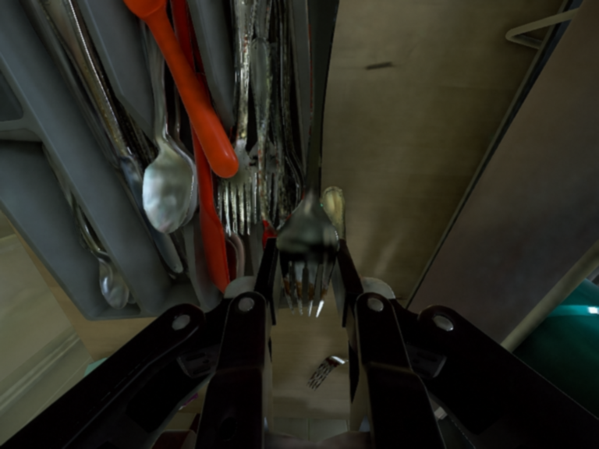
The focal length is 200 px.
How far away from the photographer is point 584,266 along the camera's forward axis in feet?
0.276

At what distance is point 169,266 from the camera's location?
0.209m

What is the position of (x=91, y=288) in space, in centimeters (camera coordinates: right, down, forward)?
(-22.6, 6.9, 21.4)

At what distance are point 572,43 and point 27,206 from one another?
38.8 cm

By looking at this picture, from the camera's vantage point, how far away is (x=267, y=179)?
0.174 metres

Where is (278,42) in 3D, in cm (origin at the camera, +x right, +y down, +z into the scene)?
(-1.4, -12.0, 12.9)

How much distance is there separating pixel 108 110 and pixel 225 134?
0.087 m

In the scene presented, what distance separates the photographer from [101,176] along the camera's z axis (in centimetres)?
17.2

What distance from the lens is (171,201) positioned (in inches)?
6.58

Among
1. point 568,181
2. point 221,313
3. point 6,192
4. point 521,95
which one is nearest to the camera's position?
point 221,313

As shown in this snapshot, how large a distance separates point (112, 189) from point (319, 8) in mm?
214

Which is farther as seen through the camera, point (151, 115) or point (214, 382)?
point (151, 115)

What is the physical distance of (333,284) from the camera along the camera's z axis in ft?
0.323

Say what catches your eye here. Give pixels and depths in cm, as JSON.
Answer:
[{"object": "silver knife", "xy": [71, 39], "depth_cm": 12.8}, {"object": "silver spoon", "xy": [162, 174], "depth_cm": 16.6}, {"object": "red utensil", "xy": [207, 222], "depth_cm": 16.9}, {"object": "fork", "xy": [296, 234], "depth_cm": 9.1}, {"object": "orange utensil", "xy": [208, 122], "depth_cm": 14.0}]

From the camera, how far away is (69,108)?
0.498 feet

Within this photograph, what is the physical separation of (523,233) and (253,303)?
0.472ft

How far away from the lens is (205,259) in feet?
0.674

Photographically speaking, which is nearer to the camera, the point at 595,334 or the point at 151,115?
the point at 595,334
